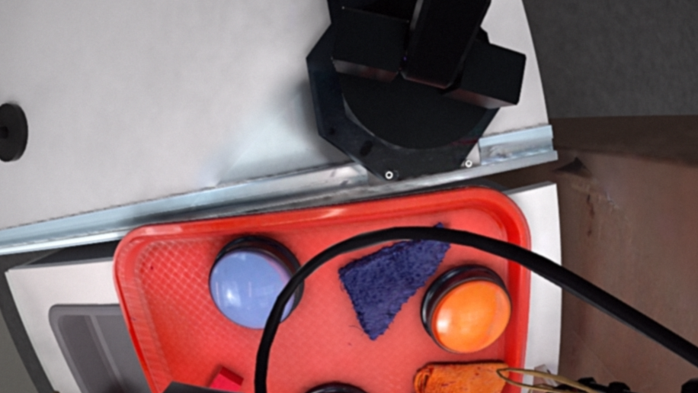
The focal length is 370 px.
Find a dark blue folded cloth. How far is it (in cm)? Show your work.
Pixel: (385, 277)
Opposite edges: (352, 307), (450, 245)
Size in pixels = √((450 − 352)² + (307 − 245)²) = 116 px
True size ≈ 9.7 cm
Depth = focal length × true size ÷ size in pixels = 370 × 9.7 ÷ 116 = 30.9 cm
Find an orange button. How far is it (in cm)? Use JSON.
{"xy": [461, 309], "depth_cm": 27.0}
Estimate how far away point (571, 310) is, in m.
0.325
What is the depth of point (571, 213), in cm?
31.3
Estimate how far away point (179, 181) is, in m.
0.320
